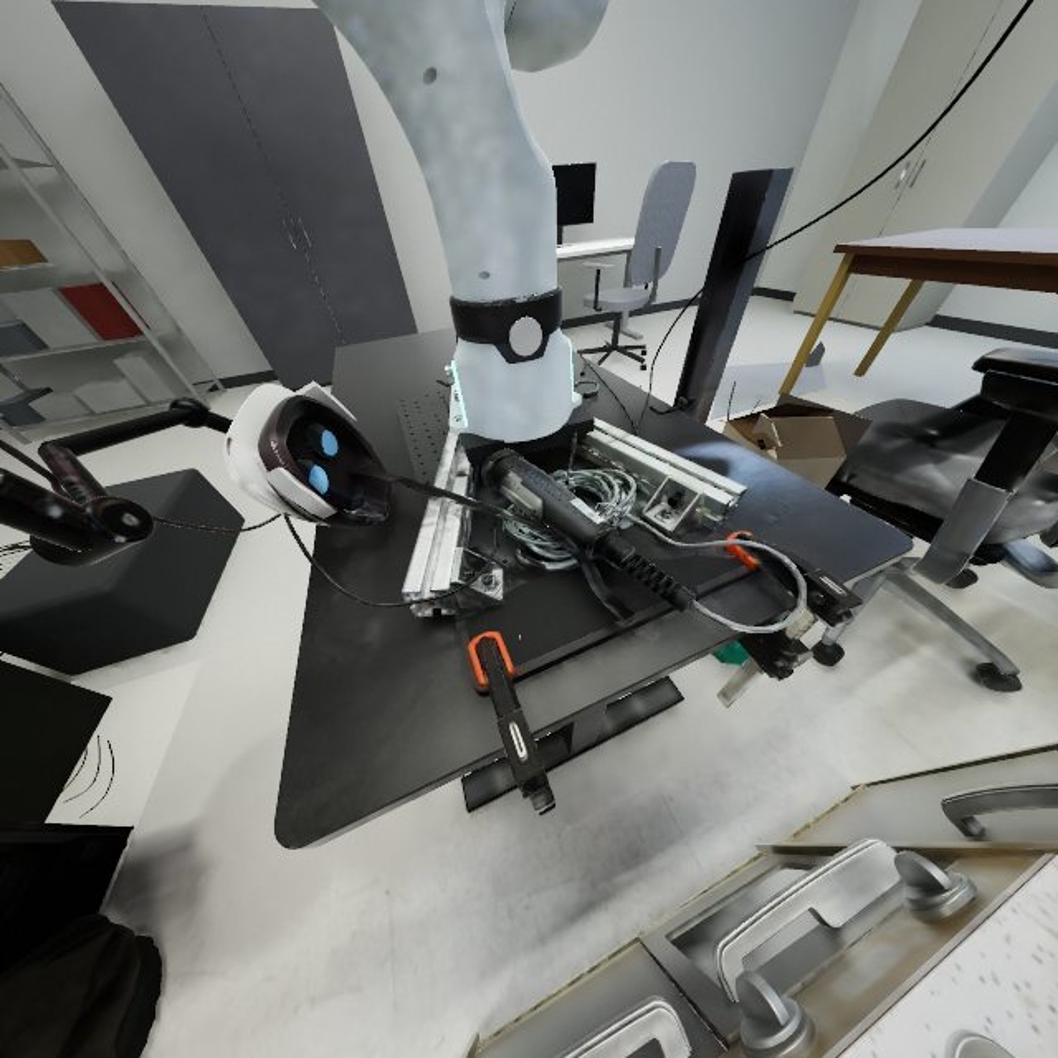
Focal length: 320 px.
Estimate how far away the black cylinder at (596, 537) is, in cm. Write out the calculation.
Real size: about 24.5 cm
Endpoints: (487, 458), (689, 604)
Apparent size = sqrt((689 - 487)^2 + (604 - 458)^2) = 249 px
Depth = focal length * real size / apparent size = 320 * 24.5 / 249 = 31.5 cm
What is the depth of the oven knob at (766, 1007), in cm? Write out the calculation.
Real size: about 4.3 cm
Endpoints: (742, 1011), (796, 1004)
Apparent size = sqrt((796 - 742)^2 + (1011 - 1004)^2) = 54 px
Depth = focal length * real size / apparent size = 320 * 4.3 / 54 = 25.5 cm
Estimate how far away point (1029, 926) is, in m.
0.24
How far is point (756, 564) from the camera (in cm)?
29.2
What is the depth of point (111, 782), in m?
0.82
